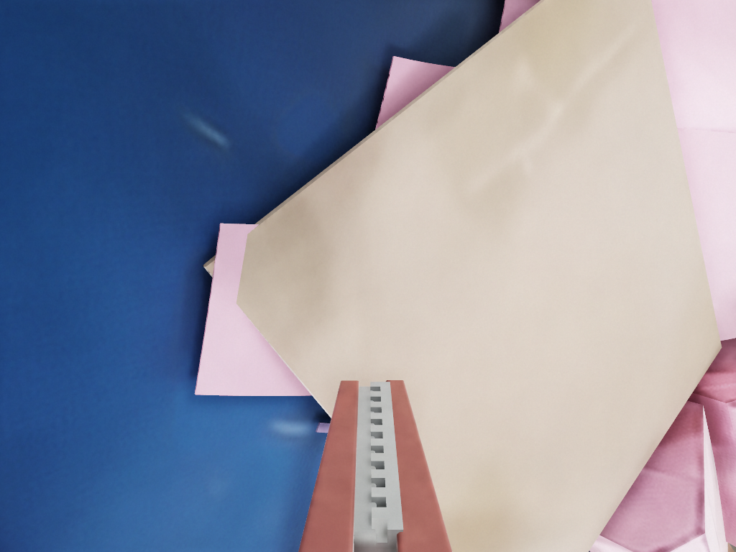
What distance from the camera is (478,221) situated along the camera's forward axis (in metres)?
0.144

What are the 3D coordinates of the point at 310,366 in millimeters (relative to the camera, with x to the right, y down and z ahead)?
(-14, 22, 121)

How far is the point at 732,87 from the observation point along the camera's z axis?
20.9 centimetres

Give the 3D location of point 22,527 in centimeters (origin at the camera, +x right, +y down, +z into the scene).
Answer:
(-6.2, 4.5, 9.1)

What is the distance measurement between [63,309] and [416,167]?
0.275 ft

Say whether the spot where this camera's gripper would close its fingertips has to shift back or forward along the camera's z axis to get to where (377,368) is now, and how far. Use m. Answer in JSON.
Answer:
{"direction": "forward", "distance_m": 0.027}

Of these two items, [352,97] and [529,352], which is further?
[529,352]

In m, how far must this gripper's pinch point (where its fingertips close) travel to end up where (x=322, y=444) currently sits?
0.038

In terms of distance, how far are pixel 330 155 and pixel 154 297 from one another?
0.171 feet

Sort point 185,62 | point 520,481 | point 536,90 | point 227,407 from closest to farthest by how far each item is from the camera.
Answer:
point 185,62 → point 227,407 → point 536,90 → point 520,481

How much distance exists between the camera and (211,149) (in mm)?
101

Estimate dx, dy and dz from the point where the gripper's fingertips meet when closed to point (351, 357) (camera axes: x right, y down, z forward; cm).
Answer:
(-0.5, -1.0, 2.2)

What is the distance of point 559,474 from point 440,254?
4.31 inches

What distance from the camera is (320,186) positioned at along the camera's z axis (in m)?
0.114

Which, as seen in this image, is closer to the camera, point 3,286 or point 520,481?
point 3,286

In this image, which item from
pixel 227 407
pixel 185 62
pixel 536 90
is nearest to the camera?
pixel 185 62

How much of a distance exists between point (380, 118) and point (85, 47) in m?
0.065

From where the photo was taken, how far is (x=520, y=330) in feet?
0.533

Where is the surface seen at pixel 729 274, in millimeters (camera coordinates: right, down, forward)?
(178, -1, 247)

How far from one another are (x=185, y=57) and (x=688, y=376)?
250 millimetres

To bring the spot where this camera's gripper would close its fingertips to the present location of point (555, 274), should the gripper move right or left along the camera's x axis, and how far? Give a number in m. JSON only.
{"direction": "right", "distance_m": 0.062}

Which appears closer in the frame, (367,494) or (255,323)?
(367,494)

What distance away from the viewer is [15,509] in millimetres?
89

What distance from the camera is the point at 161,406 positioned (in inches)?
4.11

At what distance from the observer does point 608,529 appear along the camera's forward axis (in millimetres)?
230

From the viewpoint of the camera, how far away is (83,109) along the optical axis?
8.5cm

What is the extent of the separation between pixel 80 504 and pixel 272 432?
4.3 centimetres
